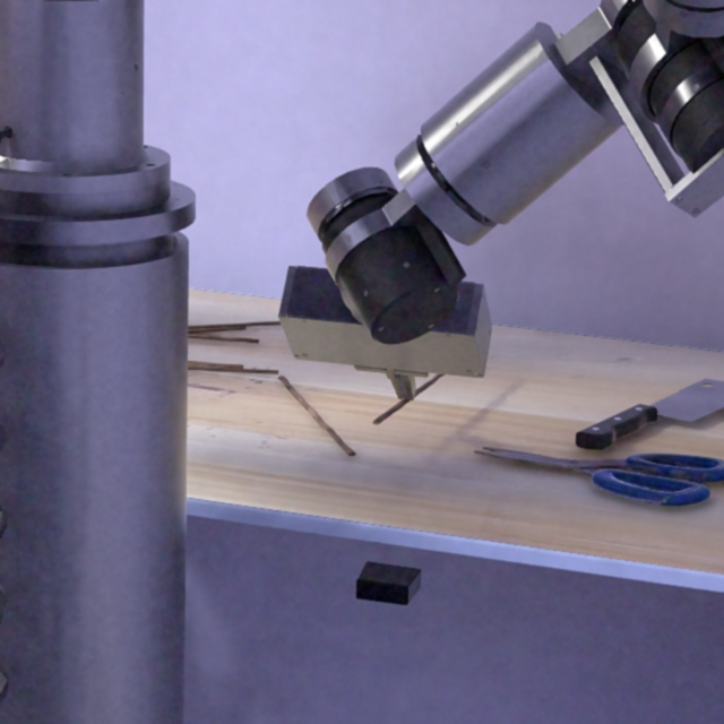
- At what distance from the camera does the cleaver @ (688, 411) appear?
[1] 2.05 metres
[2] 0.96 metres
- 1
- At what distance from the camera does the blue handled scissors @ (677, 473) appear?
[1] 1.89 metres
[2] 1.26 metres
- 1
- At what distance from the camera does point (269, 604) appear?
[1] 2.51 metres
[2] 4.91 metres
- 1
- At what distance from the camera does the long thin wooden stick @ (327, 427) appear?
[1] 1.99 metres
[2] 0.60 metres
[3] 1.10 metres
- 1
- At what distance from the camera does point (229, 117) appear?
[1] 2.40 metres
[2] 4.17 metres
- 1
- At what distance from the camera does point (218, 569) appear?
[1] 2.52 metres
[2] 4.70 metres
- 1
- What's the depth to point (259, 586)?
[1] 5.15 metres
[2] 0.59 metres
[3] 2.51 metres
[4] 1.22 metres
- 3
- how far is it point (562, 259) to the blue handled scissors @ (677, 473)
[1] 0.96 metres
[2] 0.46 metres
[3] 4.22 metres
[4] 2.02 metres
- 2
